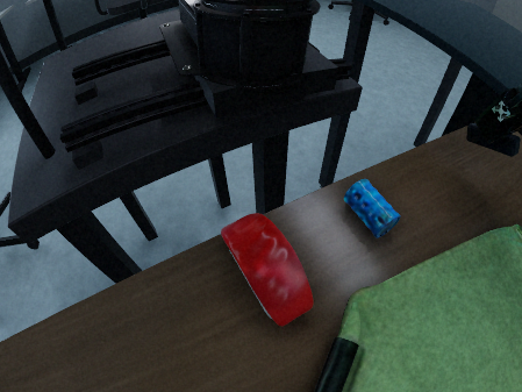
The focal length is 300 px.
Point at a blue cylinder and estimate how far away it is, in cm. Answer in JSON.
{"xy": [380, 215], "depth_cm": 18.1}
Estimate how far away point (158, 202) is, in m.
1.087
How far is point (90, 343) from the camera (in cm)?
14.4
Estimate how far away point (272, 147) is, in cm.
40.6
